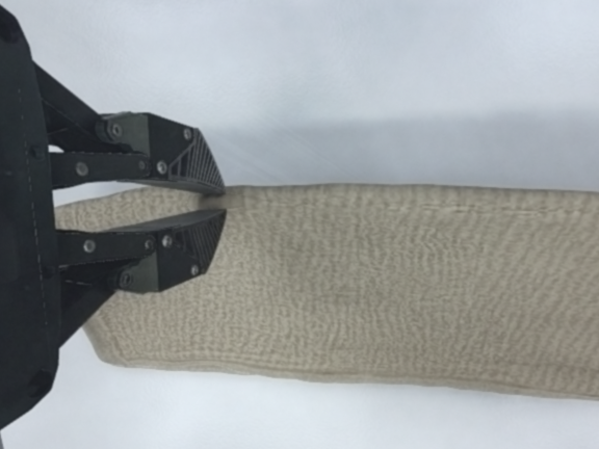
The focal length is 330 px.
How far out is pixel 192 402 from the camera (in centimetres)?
31.2

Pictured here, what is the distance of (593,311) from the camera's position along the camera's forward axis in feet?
0.628

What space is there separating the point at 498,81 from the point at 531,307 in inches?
6.02

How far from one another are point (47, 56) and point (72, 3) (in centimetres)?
4.6

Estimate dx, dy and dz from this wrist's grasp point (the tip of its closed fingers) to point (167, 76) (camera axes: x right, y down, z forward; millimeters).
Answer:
(-50, -99, 60)

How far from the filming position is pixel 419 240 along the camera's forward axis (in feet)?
0.670

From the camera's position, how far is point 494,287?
0.665ft

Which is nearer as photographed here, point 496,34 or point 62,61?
point 496,34

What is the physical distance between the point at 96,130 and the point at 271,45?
175 mm

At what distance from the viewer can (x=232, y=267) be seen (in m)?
0.252

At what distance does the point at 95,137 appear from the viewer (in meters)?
0.109

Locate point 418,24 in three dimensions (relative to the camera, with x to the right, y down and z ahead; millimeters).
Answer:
(82, -137, 220)

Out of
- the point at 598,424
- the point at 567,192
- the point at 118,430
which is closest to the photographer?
the point at 567,192

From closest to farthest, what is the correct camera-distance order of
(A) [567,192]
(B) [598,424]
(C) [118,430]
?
(A) [567,192], (B) [598,424], (C) [118,430]

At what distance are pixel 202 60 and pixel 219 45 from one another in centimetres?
1.8

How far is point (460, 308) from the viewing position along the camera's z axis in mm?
217

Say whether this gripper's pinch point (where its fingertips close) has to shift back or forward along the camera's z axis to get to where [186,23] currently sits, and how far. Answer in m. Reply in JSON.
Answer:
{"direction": "forward", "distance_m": 0.050}

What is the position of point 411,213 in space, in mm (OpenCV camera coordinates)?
(66, -6, 190)

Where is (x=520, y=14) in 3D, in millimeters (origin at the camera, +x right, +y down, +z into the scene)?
(145, -138, 205)

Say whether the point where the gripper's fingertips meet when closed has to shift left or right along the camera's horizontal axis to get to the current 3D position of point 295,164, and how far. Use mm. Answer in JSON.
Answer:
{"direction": "right", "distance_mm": 48}

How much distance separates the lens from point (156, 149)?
5.14 inches

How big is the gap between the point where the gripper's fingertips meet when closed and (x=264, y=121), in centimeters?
8.4

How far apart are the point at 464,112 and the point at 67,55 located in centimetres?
30.8

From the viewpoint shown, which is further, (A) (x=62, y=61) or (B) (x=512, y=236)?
(A) (x=62, y=61)

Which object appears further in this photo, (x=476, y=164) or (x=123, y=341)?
(x=123, y=341)

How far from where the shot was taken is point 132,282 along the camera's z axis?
118 millimetres

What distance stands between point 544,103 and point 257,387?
1.026 feet
